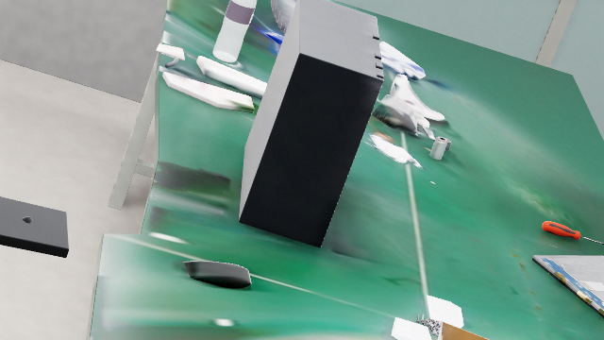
(1) What depth would a depth sensor at the camera report for the white tissue at (390, 148)?
Solution: Around 14.9ft.
(2) Depth to pixel (501, 227), please.
Solution: 14.2ft.
(3) Would the water bottle at (243, 12) be more than 9ft from the camera in this shot?
Solution: Yes.
(4) camera to pixel (461, 144) distance pls
Solution: It's 15.6ft away.
(5) What's the distance between the water bottle at (243, 12) and the white tissue at (390, 148)?
Solution: Looks like 1.6ft.
(6) Which one is more distant from the lens: pixel (356, 326) or pixel (203, 99)?
Solution: Probably pixel (203, 99).
